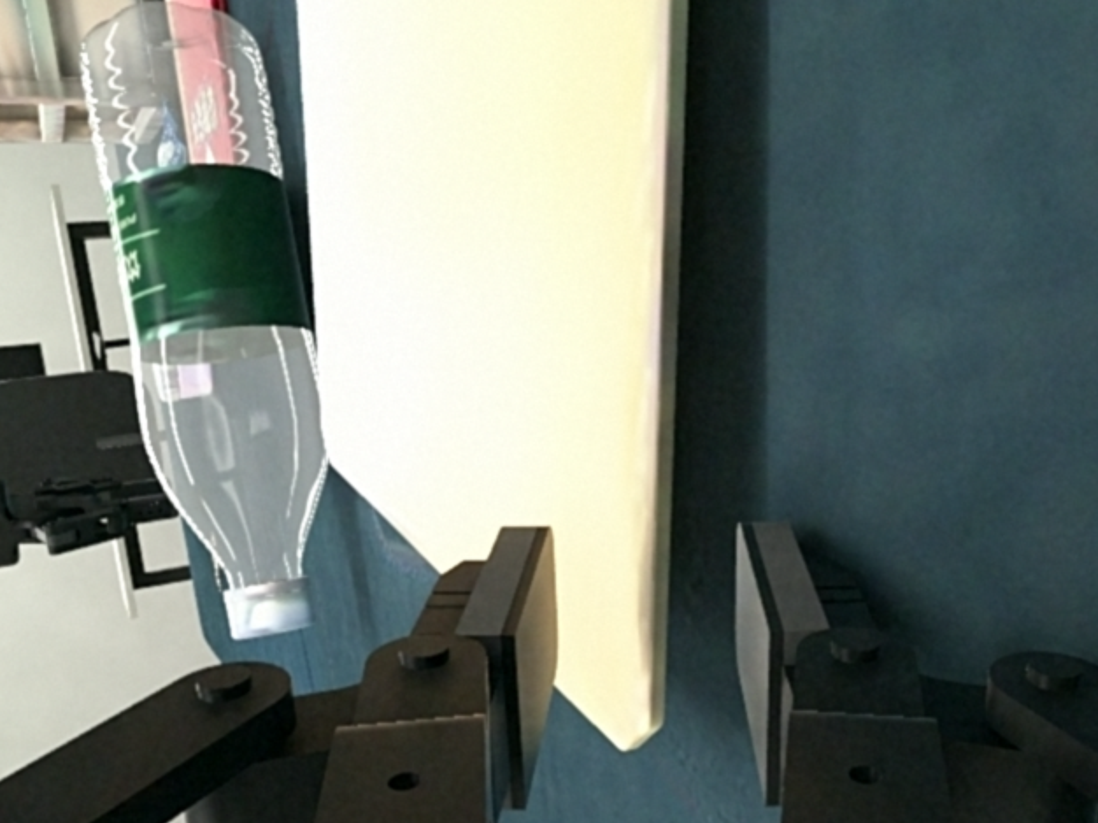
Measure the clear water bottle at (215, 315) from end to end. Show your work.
Real size ≈ 20.6 cm
Endpoints: (162, 1), (262, 584)
Apparent size = √((262 − 162)² + (584 − 1)²) = 592 px
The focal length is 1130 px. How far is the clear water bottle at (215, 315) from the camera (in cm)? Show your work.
Distance = focal length × real size / apparent size = 1130 × 20.6 / 592 = 39.3 cm
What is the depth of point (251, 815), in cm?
10.7
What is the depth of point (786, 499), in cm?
16.0
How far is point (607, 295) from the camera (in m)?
0.165
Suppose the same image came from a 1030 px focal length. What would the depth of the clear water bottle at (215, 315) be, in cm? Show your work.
Distance = focal length × real size / apparent size = 1030 × 20.6 / 592 = 35.8 cm
